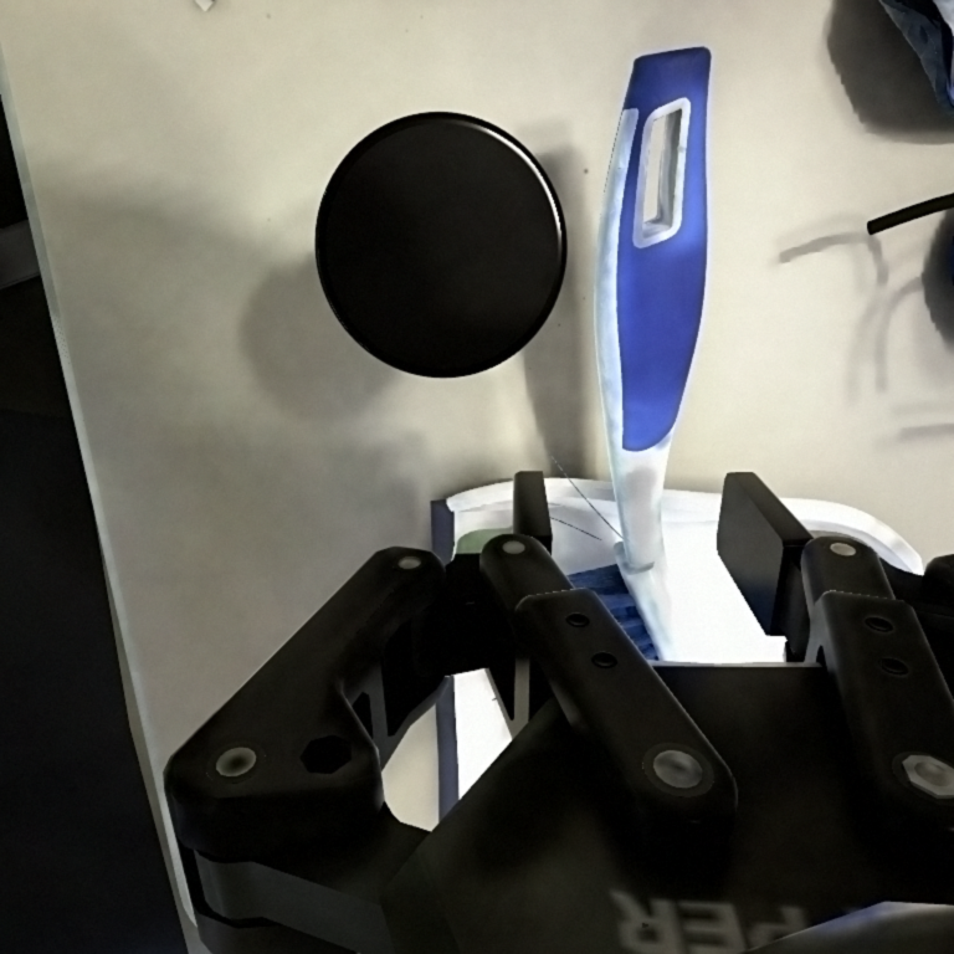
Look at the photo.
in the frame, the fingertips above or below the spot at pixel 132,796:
above
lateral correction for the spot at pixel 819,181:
right
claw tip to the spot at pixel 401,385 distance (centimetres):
11
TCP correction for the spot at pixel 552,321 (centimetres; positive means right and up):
(-1, 3)
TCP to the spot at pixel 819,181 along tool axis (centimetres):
11
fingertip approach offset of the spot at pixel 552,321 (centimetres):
9
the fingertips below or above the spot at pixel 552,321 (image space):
below
